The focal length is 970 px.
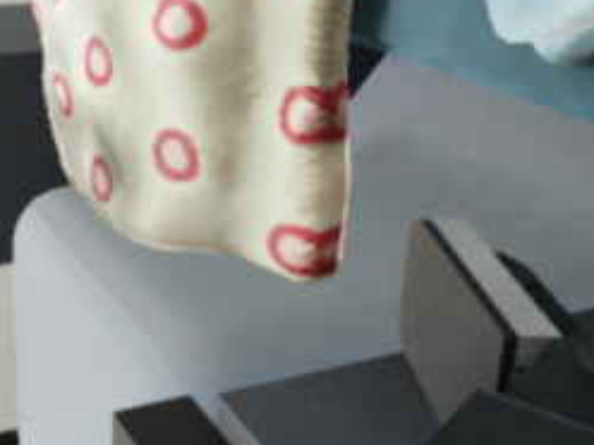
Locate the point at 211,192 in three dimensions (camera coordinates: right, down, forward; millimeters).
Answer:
(-17, -6, 191)

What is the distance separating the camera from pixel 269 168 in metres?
0.18

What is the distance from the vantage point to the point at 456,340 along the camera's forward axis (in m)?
0.13

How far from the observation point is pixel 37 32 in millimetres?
607

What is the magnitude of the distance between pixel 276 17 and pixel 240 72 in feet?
0.04

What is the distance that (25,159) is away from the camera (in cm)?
58.6

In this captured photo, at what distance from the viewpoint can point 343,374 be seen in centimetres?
27.2

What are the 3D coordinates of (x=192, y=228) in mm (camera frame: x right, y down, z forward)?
(-21, 1, 195)

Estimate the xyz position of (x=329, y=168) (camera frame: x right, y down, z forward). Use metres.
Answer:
(0.006, -0.010, 0.180)

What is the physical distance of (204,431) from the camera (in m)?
0.26

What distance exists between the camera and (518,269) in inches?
5.62

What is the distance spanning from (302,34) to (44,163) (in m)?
0.45

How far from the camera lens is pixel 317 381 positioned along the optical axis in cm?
26.7

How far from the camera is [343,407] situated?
0.26 meters
